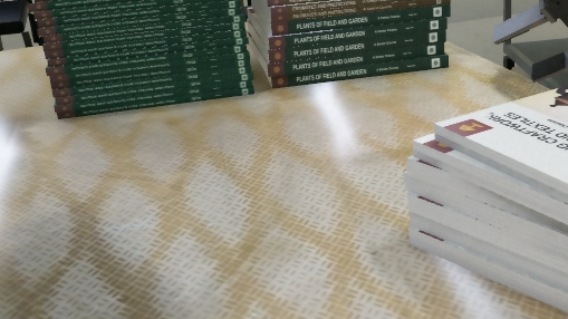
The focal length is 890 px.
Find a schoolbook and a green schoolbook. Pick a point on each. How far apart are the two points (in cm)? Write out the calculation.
Schoolbook: pixel (273, 56), depth ≈ 128.8 cm
Green schoolbook: pixel (232, 27), depth ≈ 125.9 cm
Offset in the image plane ≈ 6.7 cm
Depth offset = 128.8 - 125.9 = 2.9 cm
Total distance = √(offset in the image plane² + depth offset²) = √(6.7² + 2.9²) = 7.3 cm
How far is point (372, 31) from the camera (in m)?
1.319
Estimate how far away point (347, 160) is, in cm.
105.1
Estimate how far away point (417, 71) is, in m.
1.356
